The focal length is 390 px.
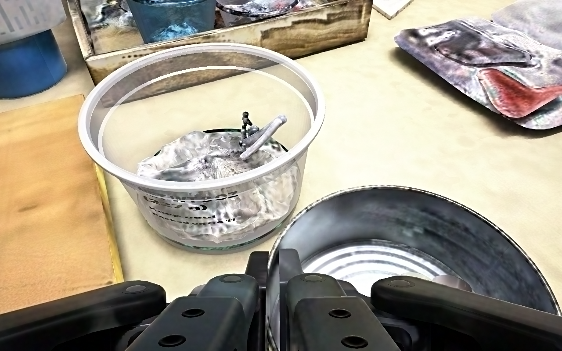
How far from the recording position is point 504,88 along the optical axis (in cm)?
27.3

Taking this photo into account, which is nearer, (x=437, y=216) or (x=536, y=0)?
(x=437, y=216)

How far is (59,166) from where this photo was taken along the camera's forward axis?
218mm

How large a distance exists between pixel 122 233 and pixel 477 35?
0.303 meters

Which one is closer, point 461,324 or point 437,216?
point 461,324

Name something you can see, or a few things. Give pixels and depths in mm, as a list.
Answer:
- clear tub [212,149]: 222 mm

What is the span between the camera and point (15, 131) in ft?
0.787

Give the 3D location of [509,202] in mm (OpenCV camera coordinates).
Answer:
(135, 16, 228)

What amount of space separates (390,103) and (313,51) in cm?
9.2

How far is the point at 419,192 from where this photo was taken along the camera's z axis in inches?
5.52

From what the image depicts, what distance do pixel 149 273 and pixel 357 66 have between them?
0.793 feet

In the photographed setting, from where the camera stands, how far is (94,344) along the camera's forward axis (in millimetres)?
80

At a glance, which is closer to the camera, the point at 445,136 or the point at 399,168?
the point at 399,168

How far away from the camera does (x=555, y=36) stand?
0.335 meters

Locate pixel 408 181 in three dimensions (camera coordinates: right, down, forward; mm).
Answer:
(79, 4, 240)

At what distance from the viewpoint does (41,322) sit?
64mm

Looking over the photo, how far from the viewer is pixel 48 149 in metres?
0.228

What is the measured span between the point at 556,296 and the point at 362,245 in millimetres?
106
